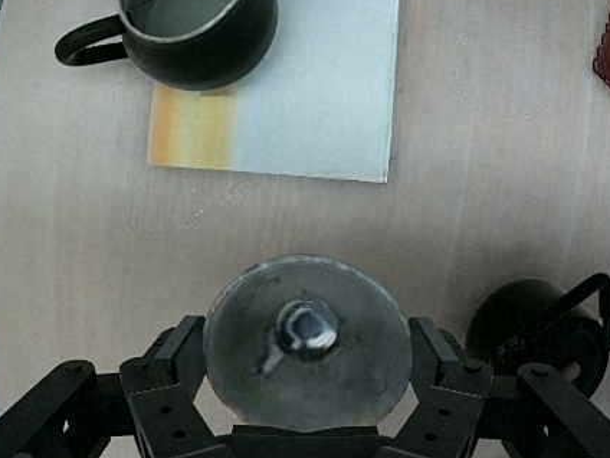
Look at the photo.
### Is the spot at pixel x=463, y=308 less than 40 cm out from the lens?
Yep

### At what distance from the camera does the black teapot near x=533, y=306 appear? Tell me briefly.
Maybe 22.4 cm.

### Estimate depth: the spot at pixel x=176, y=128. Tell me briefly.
Maybe 24.0 cm.

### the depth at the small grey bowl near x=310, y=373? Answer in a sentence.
The depth is 15.9 cm.

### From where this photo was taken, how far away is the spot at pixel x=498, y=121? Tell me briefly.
Somewhere near 24.8 cm.

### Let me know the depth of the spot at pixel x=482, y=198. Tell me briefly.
Roughly 25.7 cm from the viewpoint.

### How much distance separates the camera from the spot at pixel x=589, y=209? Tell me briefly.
Looks like 26.0 cm.

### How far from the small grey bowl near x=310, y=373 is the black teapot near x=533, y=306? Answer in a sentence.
I'd say 15.2 cm.

